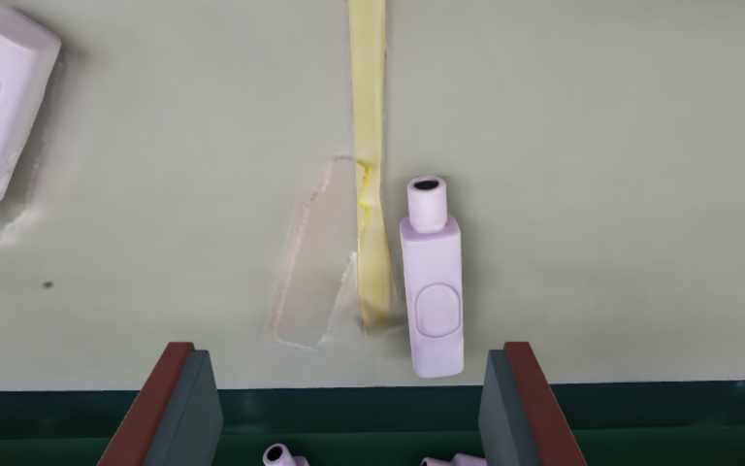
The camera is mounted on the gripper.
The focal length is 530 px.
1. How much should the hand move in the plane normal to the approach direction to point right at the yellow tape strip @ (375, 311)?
Right 0.5 centimeters, down 2.1 centimeters
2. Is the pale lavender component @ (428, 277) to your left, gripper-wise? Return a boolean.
False
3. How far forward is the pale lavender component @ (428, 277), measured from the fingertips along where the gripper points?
Roughly 3.2 centimeters
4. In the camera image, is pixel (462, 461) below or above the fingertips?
Below
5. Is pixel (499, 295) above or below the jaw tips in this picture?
Above
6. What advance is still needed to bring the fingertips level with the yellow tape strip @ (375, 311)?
Roughly 4.5 centimeters
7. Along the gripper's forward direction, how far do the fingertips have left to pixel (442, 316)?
Roughly 3.2 centimeters
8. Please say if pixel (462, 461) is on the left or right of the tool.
Right
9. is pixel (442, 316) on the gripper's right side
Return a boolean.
True
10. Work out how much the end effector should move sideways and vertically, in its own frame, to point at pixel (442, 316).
Right 2.2 centimeters, down 1.1 centimeters
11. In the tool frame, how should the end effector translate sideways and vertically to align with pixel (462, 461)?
Right 3.6 centimeters, down 9.1 centimeters
